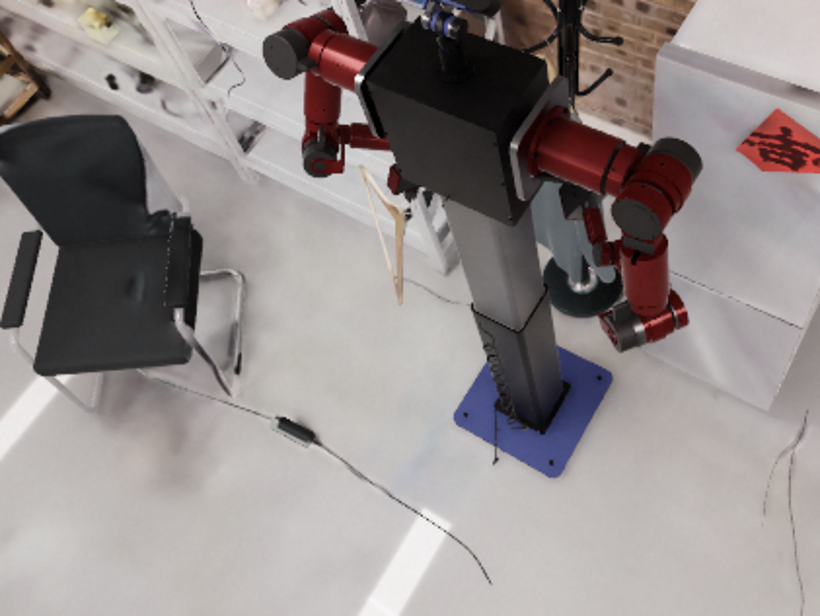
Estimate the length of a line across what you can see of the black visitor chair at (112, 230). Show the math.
True span ~ 81.6 cm
Edge pixels: (96, 115), (132, 369)
Apparent span = sqrt((132 - 96)**2 + (369 - 115)**2) = 257 px
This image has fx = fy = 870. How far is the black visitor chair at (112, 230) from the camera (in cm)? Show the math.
Depth = focal length * true span / apparent span = 870 * 81.6 / 257 = 276.2 cm
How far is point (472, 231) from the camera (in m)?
1.944
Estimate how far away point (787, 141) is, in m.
1.732
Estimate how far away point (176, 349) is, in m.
2.800
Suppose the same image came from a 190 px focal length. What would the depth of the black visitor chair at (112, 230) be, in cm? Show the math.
Depth = focal length * true span / apparent span = 190 * 81.6 / 257 = 60.3 cm
